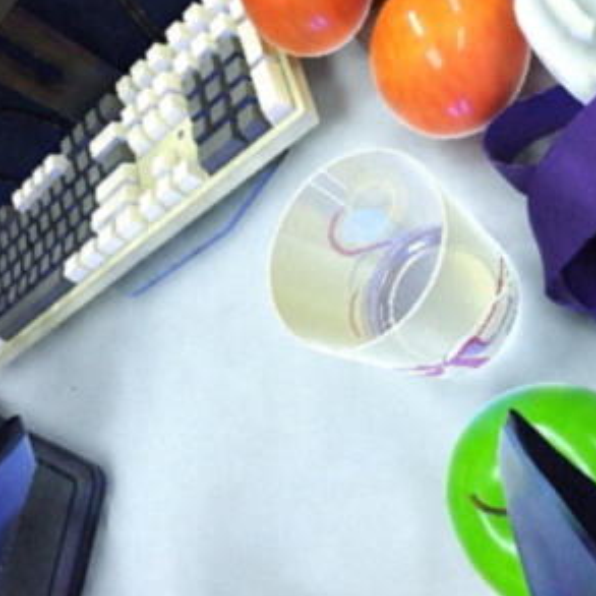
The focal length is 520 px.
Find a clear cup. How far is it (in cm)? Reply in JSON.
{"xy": [379, 271], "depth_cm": 27.3}
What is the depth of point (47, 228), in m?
0.437
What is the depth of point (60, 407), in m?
0.444
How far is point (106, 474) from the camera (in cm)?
38.1
